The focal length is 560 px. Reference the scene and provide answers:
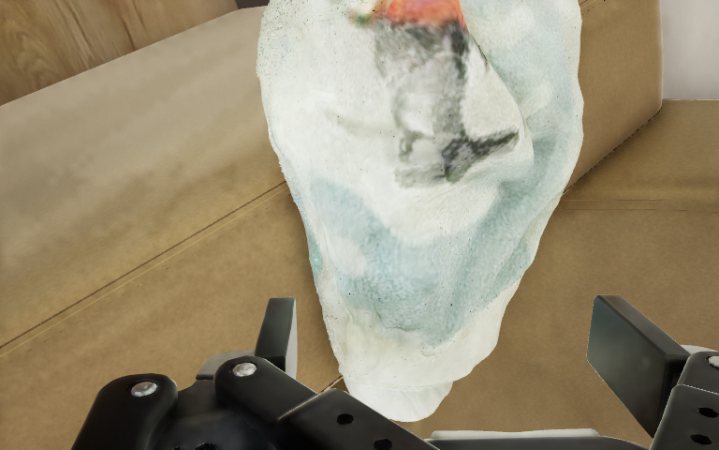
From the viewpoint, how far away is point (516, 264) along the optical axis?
0.25 meters

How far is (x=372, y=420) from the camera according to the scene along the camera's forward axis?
9.0 centimetres

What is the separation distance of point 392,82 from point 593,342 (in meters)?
0.10

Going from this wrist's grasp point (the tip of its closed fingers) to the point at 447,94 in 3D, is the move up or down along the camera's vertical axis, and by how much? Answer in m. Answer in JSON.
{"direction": "up", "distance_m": 0.067}

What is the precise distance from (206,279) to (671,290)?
0.26 metres

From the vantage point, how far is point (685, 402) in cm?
9.6

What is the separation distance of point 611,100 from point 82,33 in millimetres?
727

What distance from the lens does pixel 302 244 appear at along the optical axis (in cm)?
22.8

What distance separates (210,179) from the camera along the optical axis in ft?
0.80

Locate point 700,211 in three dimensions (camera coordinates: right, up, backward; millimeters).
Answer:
(180, 7, -296)

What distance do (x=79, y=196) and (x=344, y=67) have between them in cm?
16.1

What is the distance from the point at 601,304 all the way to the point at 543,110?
0.10m

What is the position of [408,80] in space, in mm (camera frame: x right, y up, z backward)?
(16, 46, -177)

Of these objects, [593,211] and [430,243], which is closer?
[430,243]

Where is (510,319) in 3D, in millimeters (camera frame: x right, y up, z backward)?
(106, -66, -394)

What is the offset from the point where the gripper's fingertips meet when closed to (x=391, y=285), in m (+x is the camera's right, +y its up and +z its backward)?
(-0.012, 0.003, -0.036)

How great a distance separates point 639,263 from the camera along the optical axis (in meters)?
0.33

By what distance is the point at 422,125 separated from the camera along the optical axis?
18.3cm

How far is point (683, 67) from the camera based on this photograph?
0.42 meters

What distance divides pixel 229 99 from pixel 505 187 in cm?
19.2

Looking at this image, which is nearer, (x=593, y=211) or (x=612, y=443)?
(x=612, y=443)

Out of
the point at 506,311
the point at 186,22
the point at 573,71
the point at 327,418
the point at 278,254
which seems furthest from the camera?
the point at 186,22

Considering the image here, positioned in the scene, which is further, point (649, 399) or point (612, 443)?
point (649, 399)

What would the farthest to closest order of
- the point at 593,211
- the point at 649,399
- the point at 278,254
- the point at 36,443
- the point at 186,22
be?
the point at 186,22 → the point at 593,211 → the point at 278,254 → the point at 36,443 → the point at 649,399

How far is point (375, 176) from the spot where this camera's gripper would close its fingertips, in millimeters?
53

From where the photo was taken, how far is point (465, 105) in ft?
0.59

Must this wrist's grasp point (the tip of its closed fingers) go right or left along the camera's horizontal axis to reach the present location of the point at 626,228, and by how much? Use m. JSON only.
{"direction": "right", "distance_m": 0.128}
